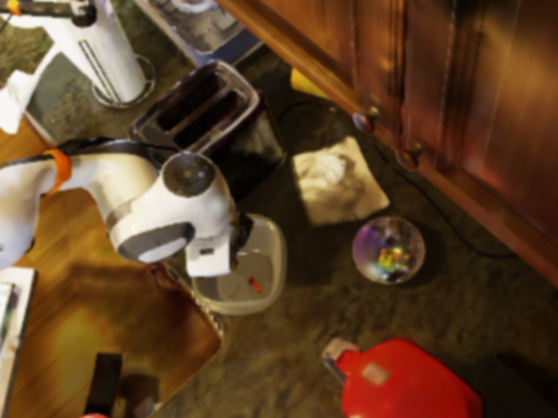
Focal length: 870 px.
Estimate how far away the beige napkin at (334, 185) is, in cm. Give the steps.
Actual span ≈ 13.9 cm
Opposite edges: (299, 199), (370, 171)
Span in the image = sqrt((370 - 299)^2 + (199 - 171)^2) = 76 px
Distance = focal length * actual span / span in the image = 870 * 13.9 / 76 = 159.1 cm
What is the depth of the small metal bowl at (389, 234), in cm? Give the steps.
Actual span ≈ 12.2 cm
Opposite edges: (353, 251), (425, 251)
Span in the image = 425 - 353 = 72 px
Distance = focal length * actual span / span in the image = 870 * 12.2 / 72 = 147.4 cm
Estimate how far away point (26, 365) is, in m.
2.435
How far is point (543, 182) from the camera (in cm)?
78.9
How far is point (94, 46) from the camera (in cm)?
153.9
